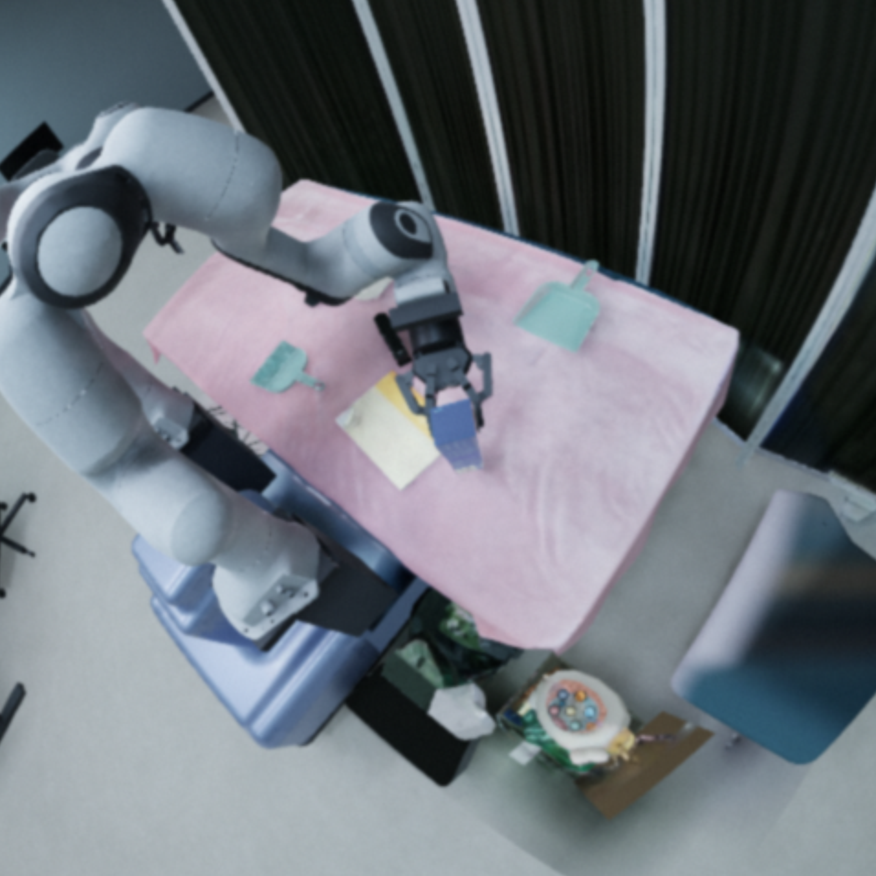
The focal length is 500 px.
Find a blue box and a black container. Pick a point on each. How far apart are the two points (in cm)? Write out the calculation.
Blue box: at (460, 431), depth ≈ 59.9 cm
Black container: at (422, 726), depth ≈ 110.0 cm
Gap in the image plane ≈ 71.9 cm
Depth gap = 110.0 − 59.9 = 50.1 cm
Straight-line distance = √(gap in the image plane² + depth gap²) = √(71.9² + 50.1²) = 87.6 cm
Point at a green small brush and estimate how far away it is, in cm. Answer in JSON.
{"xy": [294, 365], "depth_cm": 104.9}
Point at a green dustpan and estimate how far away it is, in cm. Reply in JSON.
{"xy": [547, 319], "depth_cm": 95.3}
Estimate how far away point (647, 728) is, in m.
0.948
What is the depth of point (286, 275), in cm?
58.9
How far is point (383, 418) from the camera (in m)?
0.929
